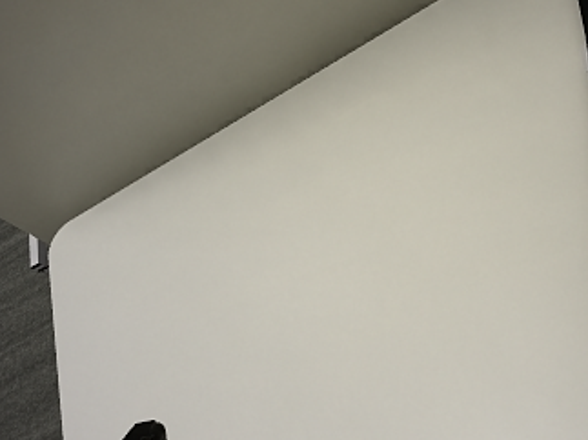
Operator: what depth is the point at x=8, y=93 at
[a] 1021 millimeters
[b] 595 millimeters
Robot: b
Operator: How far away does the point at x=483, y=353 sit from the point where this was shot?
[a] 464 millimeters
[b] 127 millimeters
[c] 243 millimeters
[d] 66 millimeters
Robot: a
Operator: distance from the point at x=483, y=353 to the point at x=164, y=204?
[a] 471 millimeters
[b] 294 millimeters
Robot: b
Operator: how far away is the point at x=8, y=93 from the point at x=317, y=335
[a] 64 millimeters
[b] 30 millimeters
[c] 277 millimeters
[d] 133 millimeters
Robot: c
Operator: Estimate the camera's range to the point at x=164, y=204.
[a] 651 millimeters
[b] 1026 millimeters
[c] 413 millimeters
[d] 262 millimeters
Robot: a
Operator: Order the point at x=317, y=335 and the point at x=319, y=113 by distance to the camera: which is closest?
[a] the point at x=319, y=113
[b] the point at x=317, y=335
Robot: b
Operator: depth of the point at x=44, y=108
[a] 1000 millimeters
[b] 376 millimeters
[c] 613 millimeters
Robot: c
